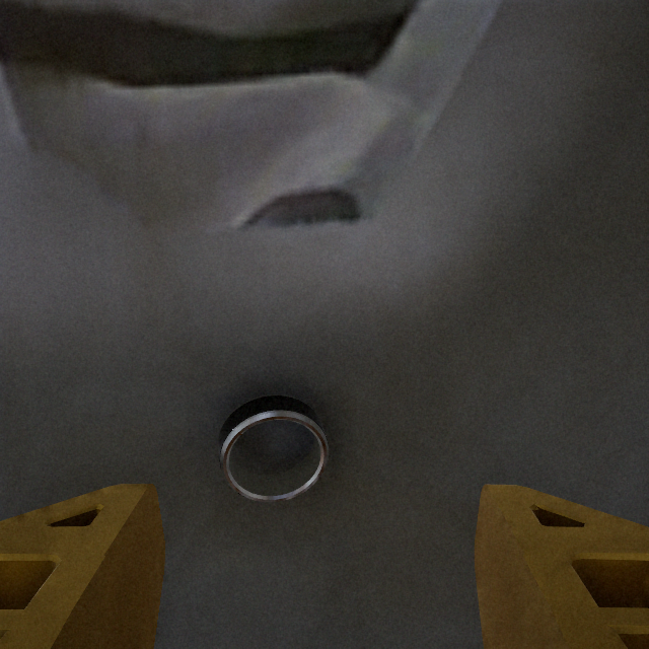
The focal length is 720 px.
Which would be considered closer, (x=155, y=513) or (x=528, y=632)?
(x=528, y=632)

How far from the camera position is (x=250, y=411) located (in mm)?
136

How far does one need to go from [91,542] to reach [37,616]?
0.045 feet

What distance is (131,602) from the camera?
80 millimetres

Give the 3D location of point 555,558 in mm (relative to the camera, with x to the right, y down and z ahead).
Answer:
(22, 23, 70)

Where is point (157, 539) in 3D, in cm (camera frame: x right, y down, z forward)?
(-2.2, 2.8, 9.3)

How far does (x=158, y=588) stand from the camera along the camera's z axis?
0.09 meters

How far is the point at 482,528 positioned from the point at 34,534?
53 millimetres

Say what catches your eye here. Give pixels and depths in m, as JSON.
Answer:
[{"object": "black silver ring", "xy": [253, 487], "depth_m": 0.143}]

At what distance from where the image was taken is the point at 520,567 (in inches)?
2.85

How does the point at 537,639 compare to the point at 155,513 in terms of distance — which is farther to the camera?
the point at 155,513

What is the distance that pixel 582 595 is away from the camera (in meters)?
0.06

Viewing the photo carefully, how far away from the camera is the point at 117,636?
7.4 centimetres

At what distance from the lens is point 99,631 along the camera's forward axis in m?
0.07

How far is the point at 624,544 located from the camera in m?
0.07

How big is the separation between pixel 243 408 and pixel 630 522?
0.08 meters
